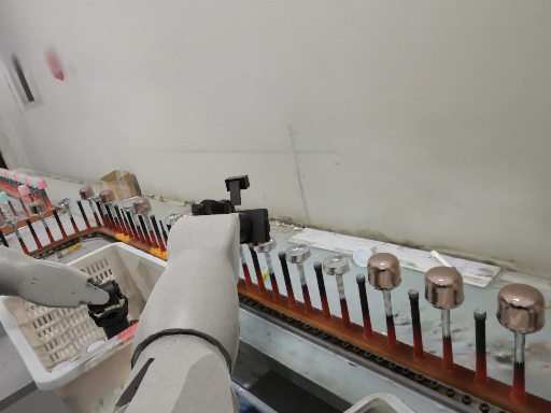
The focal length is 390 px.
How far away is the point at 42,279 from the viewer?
2.738 ft

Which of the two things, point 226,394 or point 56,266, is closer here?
point 226,394

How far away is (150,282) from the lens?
1.097m

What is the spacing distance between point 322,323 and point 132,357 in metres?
0.521

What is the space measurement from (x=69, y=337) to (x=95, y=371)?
0.511m

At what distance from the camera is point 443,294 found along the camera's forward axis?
1.857 feet

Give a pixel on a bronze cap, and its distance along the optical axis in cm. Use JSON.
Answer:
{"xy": [385, 268], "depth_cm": 63.4}

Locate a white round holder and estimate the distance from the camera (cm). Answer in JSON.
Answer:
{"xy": [361, 255], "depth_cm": 105.5}

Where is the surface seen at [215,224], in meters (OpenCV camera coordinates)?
(-0.084, 0.025, 0.554)

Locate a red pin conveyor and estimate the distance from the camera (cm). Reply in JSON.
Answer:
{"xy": [433, 369], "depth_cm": 65.2}

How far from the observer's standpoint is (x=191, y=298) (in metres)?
0.386

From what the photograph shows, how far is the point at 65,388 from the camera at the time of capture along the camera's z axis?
69.6cm

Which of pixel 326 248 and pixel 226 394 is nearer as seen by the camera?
pixel 226 394

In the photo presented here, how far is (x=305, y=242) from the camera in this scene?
1243 millimetres

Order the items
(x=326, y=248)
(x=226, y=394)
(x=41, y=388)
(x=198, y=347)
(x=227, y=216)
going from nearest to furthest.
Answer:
(x=226, y=394) < (x=198, y=347) < (x=227, y=216) < (x=41, y=388) < (x=326, y=248)

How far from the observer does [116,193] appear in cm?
232.4

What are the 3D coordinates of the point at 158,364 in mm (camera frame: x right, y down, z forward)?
(-91, 123, 306)

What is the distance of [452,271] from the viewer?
57.7 cm

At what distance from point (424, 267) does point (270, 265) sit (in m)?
0.393

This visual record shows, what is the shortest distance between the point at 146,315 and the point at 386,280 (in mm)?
400
